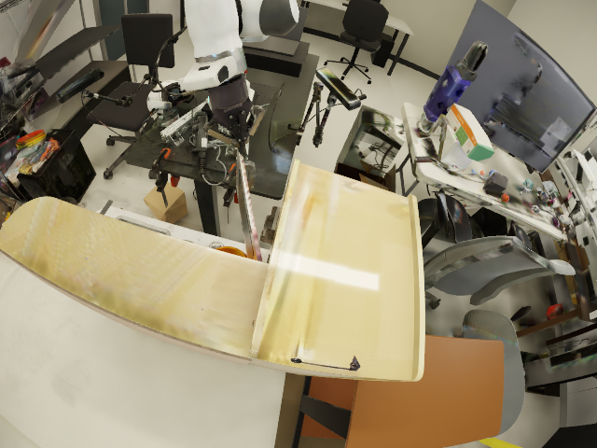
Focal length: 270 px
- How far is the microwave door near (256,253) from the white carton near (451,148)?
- Roughly 105.1 cm
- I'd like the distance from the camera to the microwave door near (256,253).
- Roughly 46.4 cm
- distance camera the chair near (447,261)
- Roughly 88.1 cm
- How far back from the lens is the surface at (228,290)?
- Roughly 40.8 cm
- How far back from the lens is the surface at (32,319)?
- Roughly 95.2 cm
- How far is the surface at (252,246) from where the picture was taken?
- Roughly 50.0 cm
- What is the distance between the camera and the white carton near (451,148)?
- Roughly 105.3 cm
